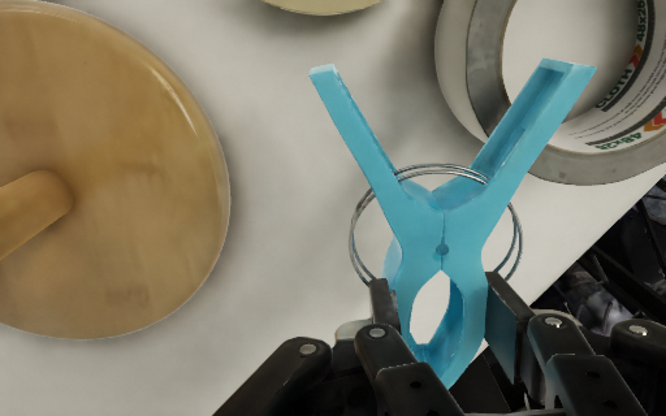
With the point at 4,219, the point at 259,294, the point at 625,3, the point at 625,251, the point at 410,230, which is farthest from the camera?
the point at 625,251

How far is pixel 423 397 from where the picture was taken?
91mm

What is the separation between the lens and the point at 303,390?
10.9cm

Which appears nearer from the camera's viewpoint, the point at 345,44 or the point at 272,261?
the point at 345,44

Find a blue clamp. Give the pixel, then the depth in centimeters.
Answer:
(415, 256), 15.0 centimeters

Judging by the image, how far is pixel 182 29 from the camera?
20.3cm

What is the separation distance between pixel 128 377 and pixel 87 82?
16.8cm

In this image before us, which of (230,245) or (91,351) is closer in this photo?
(230,245)

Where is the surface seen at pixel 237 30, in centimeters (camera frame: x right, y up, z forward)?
(-4.1, 7.7, 20.3)

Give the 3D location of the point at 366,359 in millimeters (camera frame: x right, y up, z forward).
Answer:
(8, -37, 113)

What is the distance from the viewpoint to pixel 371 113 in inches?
8.55

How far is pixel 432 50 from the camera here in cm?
20.7

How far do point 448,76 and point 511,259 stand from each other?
0.358 ft

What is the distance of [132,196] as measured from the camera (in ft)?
0.71

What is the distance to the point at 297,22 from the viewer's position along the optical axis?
7.97 inches

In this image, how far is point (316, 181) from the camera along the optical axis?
22.9 cm

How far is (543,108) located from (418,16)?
0.09 metres

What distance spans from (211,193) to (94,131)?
0.184 ft
